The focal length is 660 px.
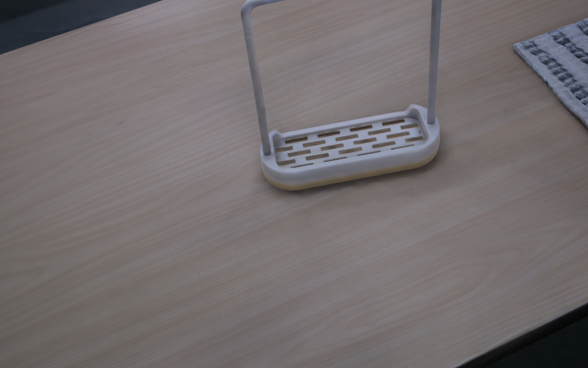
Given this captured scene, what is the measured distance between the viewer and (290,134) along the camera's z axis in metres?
0.64

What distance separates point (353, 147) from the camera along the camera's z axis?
619 millimetres

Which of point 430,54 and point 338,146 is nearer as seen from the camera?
point 430,54

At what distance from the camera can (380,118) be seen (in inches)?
25.05

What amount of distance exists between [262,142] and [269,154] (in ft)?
0.05

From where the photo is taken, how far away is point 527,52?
0.69 metres

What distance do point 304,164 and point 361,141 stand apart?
0.214 ft

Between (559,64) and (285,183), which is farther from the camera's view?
(559,64)

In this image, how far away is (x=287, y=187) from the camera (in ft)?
1.98

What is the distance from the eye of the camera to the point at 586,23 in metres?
0.71

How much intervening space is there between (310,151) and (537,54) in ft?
0.87

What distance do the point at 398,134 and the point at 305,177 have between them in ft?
0.36

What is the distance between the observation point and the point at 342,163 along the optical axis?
589 mm

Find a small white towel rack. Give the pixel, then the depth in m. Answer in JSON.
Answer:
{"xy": [305, 169], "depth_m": 0.589}

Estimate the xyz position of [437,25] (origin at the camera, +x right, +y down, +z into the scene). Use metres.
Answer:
(0.115, -0.128, 0.530)

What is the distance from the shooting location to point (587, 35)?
0.70 m

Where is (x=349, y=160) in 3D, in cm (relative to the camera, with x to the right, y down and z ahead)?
(5.0, -2.1, 59.0)

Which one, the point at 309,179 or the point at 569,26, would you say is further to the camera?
the point at 569,26
